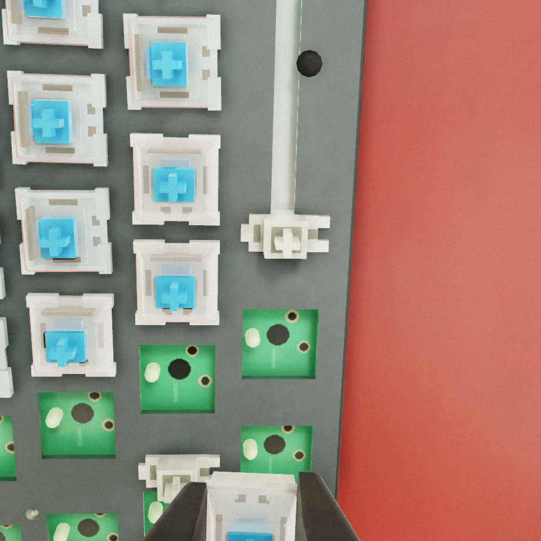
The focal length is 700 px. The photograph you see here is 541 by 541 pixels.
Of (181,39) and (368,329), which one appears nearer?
(181,39)

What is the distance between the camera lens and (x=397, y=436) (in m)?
0.15

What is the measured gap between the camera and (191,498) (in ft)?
0.33

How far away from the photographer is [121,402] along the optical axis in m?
0.13

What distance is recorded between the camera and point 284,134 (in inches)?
4.93

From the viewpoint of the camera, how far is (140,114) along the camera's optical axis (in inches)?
4.64

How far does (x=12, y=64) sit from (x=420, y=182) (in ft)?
0.26

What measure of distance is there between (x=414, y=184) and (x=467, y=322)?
0.03 m

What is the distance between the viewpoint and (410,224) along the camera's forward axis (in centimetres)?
14.2

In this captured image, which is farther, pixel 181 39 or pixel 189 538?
pixel 181 39

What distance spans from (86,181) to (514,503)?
0.12m

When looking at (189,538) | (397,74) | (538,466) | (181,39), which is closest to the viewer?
(189,538)

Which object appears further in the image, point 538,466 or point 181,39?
point 538,466

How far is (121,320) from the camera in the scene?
12.8cm

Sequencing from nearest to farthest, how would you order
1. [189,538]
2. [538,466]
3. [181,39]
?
[189,538] → [181,39] → [538,466]

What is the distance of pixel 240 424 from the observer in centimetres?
13.5

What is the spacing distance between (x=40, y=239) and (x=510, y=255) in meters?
0.09

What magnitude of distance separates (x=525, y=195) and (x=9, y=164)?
0.10m

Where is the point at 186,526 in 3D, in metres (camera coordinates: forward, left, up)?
(0.092, 0.011, -0.033)

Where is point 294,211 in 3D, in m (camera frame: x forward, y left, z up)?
(0.124, -0.004, 0.010)

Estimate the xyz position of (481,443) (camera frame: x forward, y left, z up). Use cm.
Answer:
(15.6, -4.7, -3.8)

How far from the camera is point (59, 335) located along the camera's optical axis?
0.397ft
